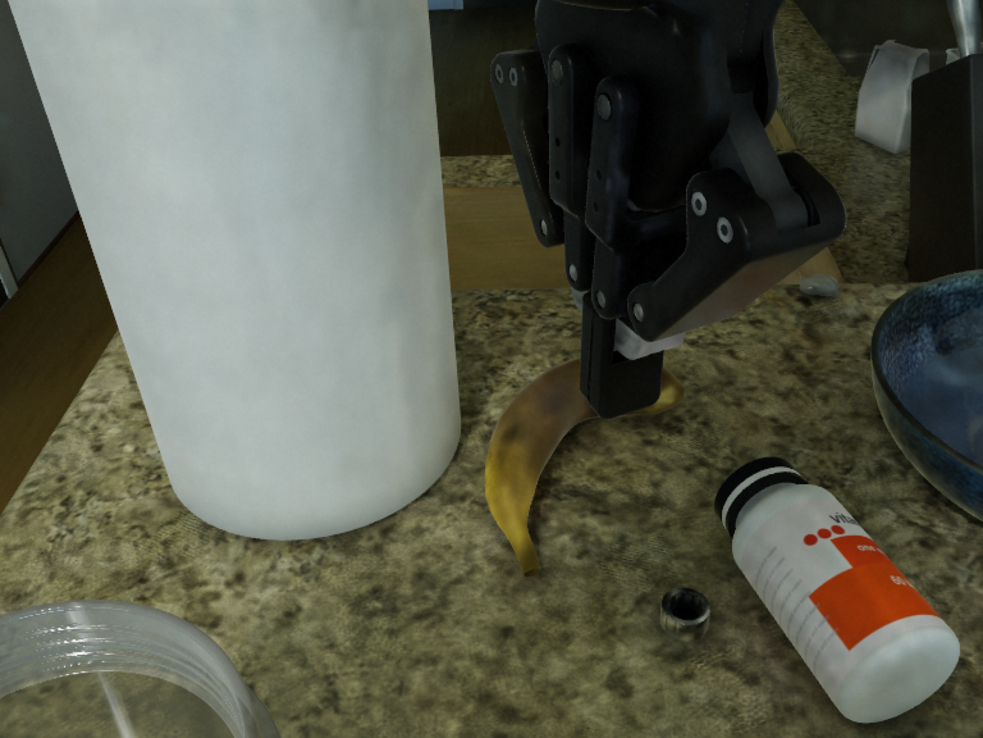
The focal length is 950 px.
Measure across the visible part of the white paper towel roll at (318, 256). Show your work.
True size ≈ 14.2 cm
Edges: (101, 274), (446, 246)
Apparent size = √((446 - 101)² + (274 - 246)²) = 346 px
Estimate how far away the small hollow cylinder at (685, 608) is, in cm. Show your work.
True size ≈ 2.2 cm
Edges: (685, 586), (685, 641)
Apparent size = 641 - 586 = 55 px
Distance from the camera = focal length · true size / apparent size = 950 · 2.2 / 55 = 38.0 cm
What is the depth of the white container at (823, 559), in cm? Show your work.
True size ≈ 4.9 cm
Edges: (784, 634), (881, 549)
Apparent size = √((881 - 784)² + (634 - 549)²) = 129 px
Distance from the camera = focal length · true size / apparent size = 950 · 4.9 / 129 = 36.1 cm
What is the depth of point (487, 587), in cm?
42.2
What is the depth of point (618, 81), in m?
0.218
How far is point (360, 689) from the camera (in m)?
0.383
